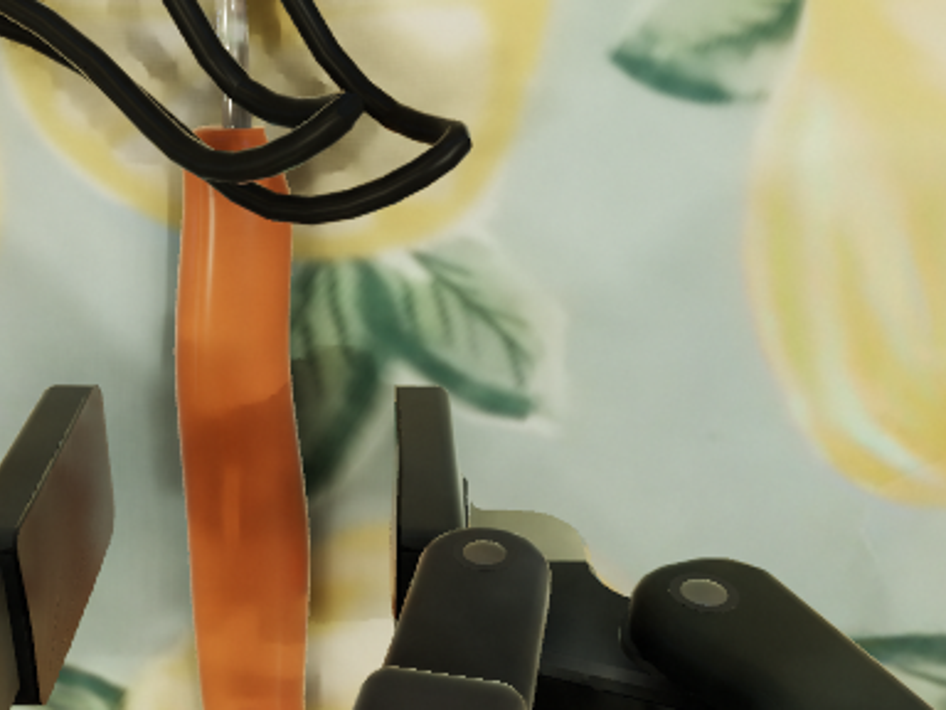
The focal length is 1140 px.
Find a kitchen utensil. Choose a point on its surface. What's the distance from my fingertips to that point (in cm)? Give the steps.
Where the fingertips would meet: pixel (252, 453), depth ≈ 15.0 cm
Kitchen utensil: pixel (225, 289), depth ≈ 15.1 cm
Forward = object depth − fingertip depth = 15.1 − 15.0 = 0.1 cm
Right of the fingertips ≈ -0.4 cm
Down from the fingertips ≈ -2.2 cm
Distance = √(forward² + right² + down²) = √(0.1² + (-0.4)² + (-2.2)²) = 2.2 cm
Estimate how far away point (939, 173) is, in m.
0.158
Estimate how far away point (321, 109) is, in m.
0.117
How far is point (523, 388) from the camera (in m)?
0.168
